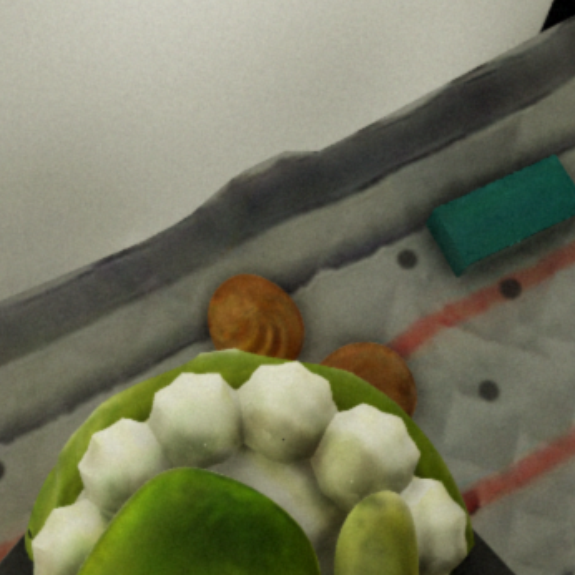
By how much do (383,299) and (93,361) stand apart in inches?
4.90

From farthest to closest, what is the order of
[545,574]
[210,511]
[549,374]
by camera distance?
1. [549,374]
2. [545,574]
3. [210,511]

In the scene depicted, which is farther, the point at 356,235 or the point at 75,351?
the point at 356,235

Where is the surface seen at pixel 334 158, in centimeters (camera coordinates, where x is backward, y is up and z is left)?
(-37.3, 5.7, -2.1)

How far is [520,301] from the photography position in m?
0.36

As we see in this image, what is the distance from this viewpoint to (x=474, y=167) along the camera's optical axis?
0.38m

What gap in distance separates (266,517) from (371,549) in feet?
0.04

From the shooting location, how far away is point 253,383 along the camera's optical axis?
4.32 inches

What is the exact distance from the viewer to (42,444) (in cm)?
32.5

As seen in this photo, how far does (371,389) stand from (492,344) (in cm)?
23.7

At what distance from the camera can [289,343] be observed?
0.34m

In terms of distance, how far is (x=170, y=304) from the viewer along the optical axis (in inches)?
13.65

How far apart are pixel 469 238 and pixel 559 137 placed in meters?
0.08

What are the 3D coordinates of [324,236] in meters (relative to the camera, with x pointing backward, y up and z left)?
(-0.361, 0.022, -0.016)

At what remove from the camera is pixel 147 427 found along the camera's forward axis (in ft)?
0.35

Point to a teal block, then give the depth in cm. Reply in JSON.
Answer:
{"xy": [469, 225], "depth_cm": 35.1}

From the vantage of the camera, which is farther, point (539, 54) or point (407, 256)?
point (539, 54)

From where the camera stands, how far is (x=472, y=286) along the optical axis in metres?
0.36
